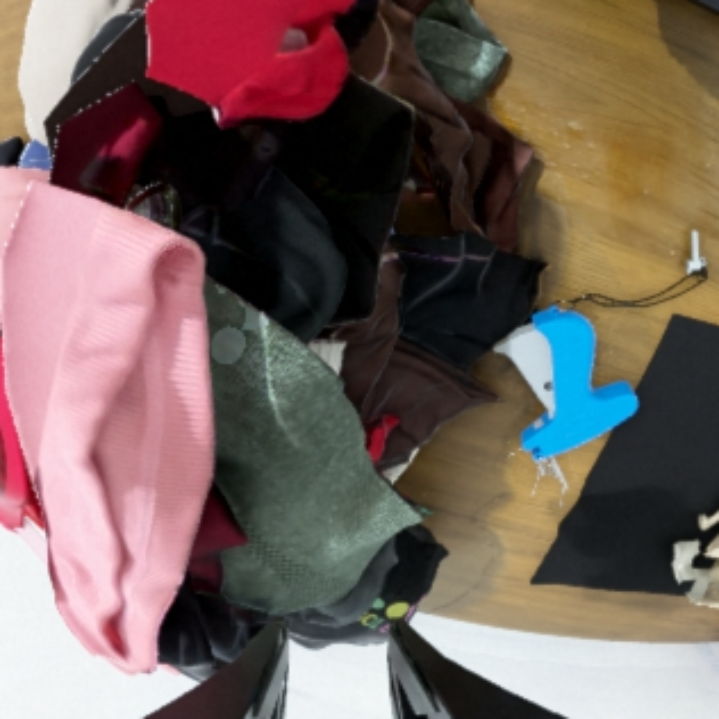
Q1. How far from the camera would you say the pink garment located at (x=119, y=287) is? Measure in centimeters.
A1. 13.0 centimeters.

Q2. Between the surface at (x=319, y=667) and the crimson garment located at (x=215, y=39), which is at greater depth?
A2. The surface at (x=319, y=667).

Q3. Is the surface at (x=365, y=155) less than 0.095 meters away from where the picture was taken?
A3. No.

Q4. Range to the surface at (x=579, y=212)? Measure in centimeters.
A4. 28.2 centimeters.

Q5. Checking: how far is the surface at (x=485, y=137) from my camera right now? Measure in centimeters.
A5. 25.4 centimeters.

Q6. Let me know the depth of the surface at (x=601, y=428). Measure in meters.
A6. 0.330 meters.

